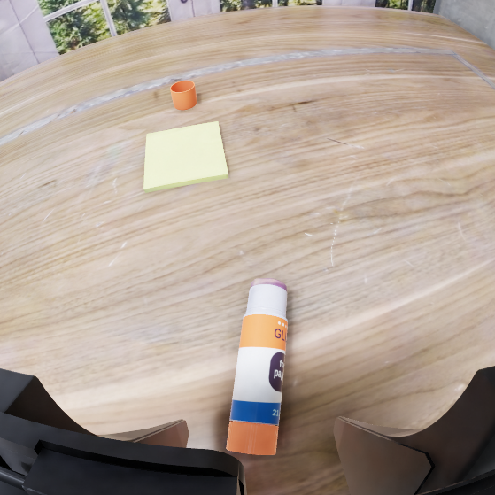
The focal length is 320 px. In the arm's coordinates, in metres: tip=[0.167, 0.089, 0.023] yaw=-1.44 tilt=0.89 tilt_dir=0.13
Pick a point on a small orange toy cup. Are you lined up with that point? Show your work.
Small orange toy cup: at (187, 100)
Spot straight below the gripper: (260, 427)
Gap right in the picture: about -0.076 m
Gap up in the picture: about 0.307 m
Picture right, in the arm's axes = (cos(yaw), sin(yaw)) = (cos(-1.44), sin(-1.44)) = (0.130, -0.991)
Picture up, in the arm's axes = (-sin(yaw), cos(yaw)) = (0.991, 0.130)
Move = gap right * picture right + gap up * picture up = -0.076 * (0.130, -0.991) + 0.307 * (0.991, 0.130) = (0.294, 0.115) m
New position = tip + move = (0.167, 0.089) + (0.294, 0.115) = (0.461, 0.204) m
Length of the move = sqrt(0.294^2 + 0.115^2) = 0.316 m
Lined up (within 0.02 m)? 0.316 >= 0.02, so no
